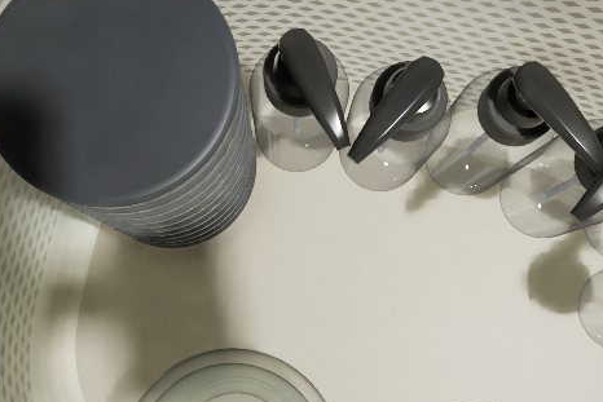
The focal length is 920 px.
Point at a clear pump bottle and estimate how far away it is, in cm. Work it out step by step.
Location: (303, 127)
Endpoints: (249, 101), (349, 99)
Span in pixels = √((349 − 249)² + (101 − 99)²) = 100 px
Actual span ≈ 3.8 cm
Distance from the camera = focal length × actual span / span in pixels = 920 × 3.8 / 100 = 35.0 cm
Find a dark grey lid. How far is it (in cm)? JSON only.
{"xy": [84, 38], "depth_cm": 27.6}
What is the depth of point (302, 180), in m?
0.447
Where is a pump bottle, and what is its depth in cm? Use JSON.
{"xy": [510, 128], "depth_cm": 33.2}
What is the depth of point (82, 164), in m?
0.268
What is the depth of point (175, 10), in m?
0.278
